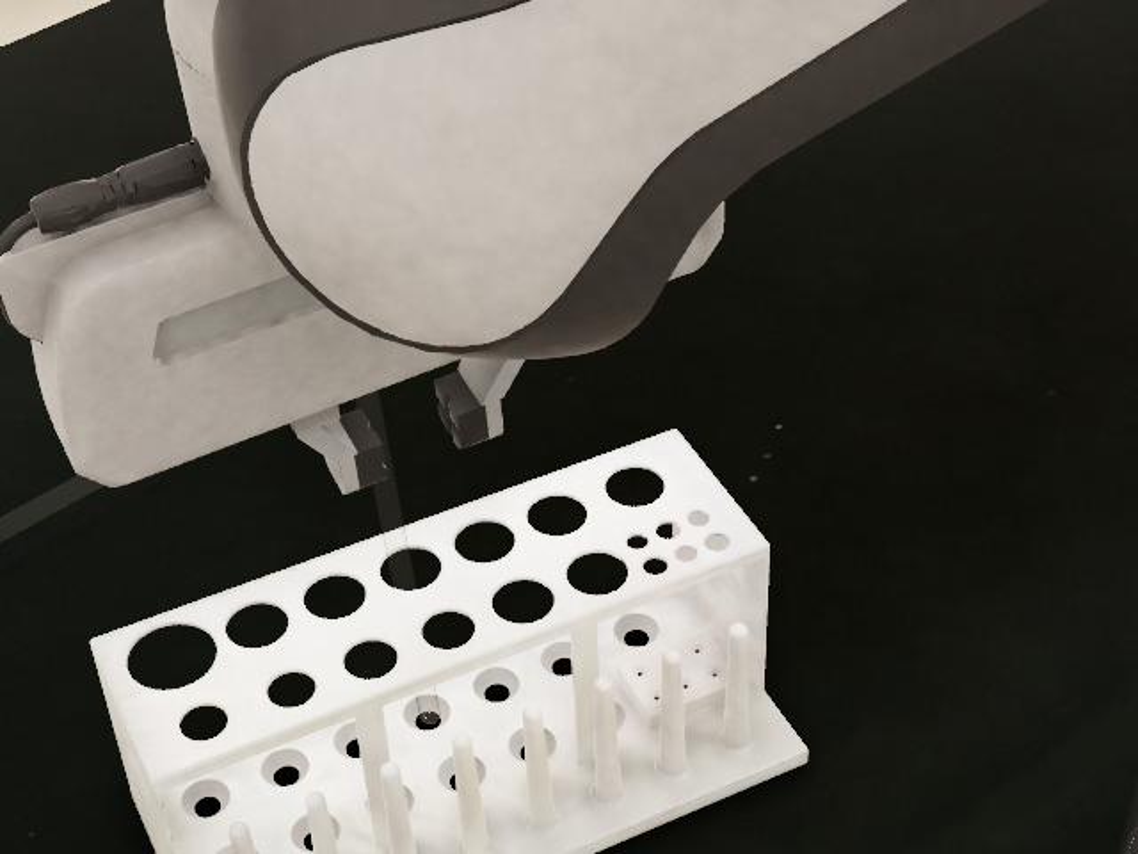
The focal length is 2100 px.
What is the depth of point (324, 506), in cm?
88.9
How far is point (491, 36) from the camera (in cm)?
35.6
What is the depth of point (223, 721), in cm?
80.3
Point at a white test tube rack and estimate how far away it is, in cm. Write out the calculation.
Location: (655, 764)
Edges: (142, 818), (767, 592)
Size in the image = √((767 - 142)² + (818 - 592)²) = 665 px
Real size ≈ 24.0 cm
Depth = focal length · real size / size in the image = 2100 · 24.0 / 665 = 75.8 cm
